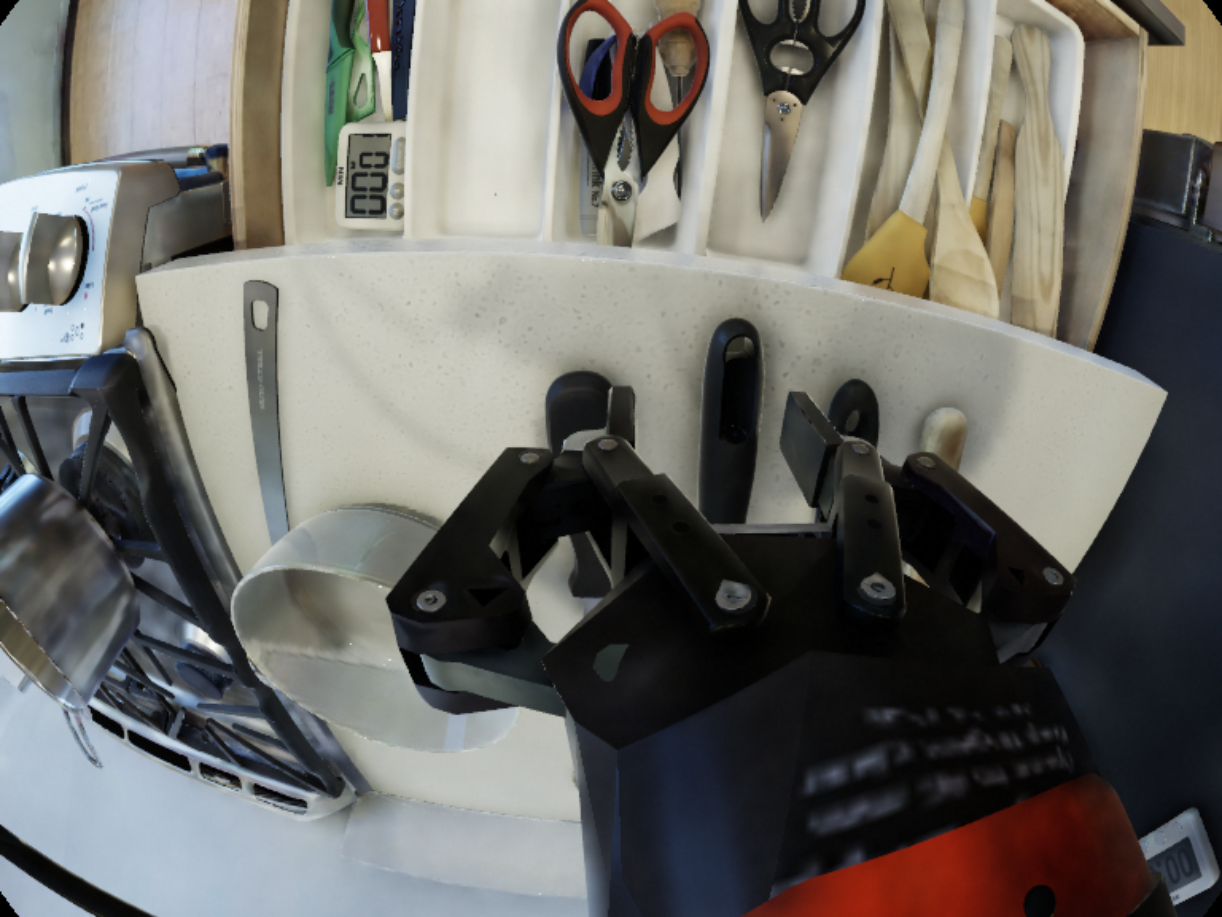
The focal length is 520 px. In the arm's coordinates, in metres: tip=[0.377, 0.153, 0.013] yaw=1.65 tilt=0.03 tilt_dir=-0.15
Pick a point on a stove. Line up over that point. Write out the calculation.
Stove: at (107, 400)
Where the gripper would land: (688, 351)
Gap right in the picture ≈ -0.307 m
Gap up in the picture ≈ 0.001 m
Picture right, in the arm's axes = (cos(yaw), sin(yaw)) = (cos(1.65), sin(1.65)) = (-0.079, 0.997)
Picture up, in the arm's axes = (-sin(yaw), cos(yaw)) = (-0.997, -0.079)
Move = gap right · picture right + gap up · picture up = -0.307 · (-0.079, 0.997) + 0.001 · (-0.997, -0.079) = (0.023, -0.306) m
New position = tip + move = (0.377, 0.153) + (0.023, -0.306) = (0.400, -0.153) m
Distance to move = √(0.023² + (-0.306)²) = 0.307 m
Lined up already (within 0.02 m)? 0.307 ≥ 0.02, so no
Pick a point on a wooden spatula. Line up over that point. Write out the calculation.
Wooden spatula: at (1042, 147)
Where the gripper would land: (688, 351)
Gap right in the picture ≈ 0.290 m
Gap up in the picture ≈ 0.152 m
Picture right, in the arm's axes = (cos(yaw), sin(yaw)) = (cos(1.65), sin(1.65)) = (-0.079, 0.997)
Picture up, in the arm's axes = (-sin(yaw), cos(yaw)) = (-0.997, -0.079)
Move = gap right · picture right + gap up · picture up = 0.290 · (-0.079, 0.997) + 0.152 · (-0.997, -0.079) = (-0.174, 0.277) m
New position = tip + move = (0.377, 0.153) + (-0.174, 0.277) = (0.203, 0.430) m
Distance to move = √((-0.174)² + 0.277²) = 0.327 m
Lined up already (within 0.02 m)? 0.327 ≥ 0.02, so no
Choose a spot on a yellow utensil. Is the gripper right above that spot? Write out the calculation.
Yellow utensil: at (893, 252)
Where the gripper would land: (688, 351)
Gap right in the picture ≈ 0.144 m
Gap up in the picture ≈ 0.043 m
Picture right, in the arm's axes = (cos(yaw), sin(yaw)) = (cos(1.65), sin(1.65)) = (-0.079, 0.997)
Picture up, in the arm's axes = (-sin(yaw), cos(yaw)) = (-0.997, -0.079)
Move = gap right · picture right + gap up · picture up = 0.144 · (-0.079, 0.997) + 0.043 · (-0.997, -0.079) = (-0.054, 0.140) m
New position = tip + move = (0.377, 0.153) + (-0.054, 0.140) = (0.323, 0.293) m
Distance to move = √((-0.054)² + 0.140²) = 0.150 m
Lined up (within 0.02 m)? 0.150 ≥ 0.02, so no
